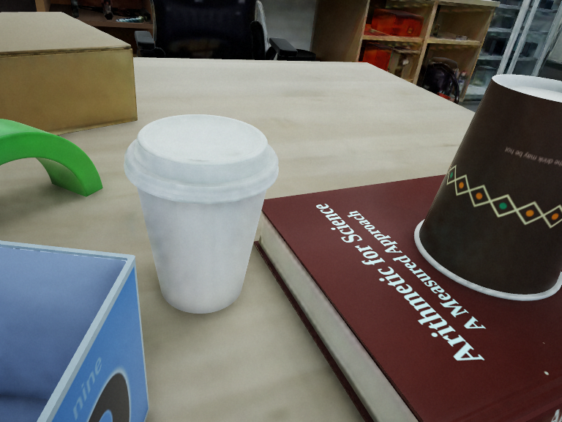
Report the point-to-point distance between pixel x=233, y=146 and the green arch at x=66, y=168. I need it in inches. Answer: 6.9 inches
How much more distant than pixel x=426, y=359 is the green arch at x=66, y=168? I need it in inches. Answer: 5.2 inches
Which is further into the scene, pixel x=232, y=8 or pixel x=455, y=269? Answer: pixel x=232, y=8
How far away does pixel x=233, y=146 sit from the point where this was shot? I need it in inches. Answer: 8.6 inches
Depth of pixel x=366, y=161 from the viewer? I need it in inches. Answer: 18.6 inches
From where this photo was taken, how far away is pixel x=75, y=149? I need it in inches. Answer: 12.6 inches
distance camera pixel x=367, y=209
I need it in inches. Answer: 12.0 inches
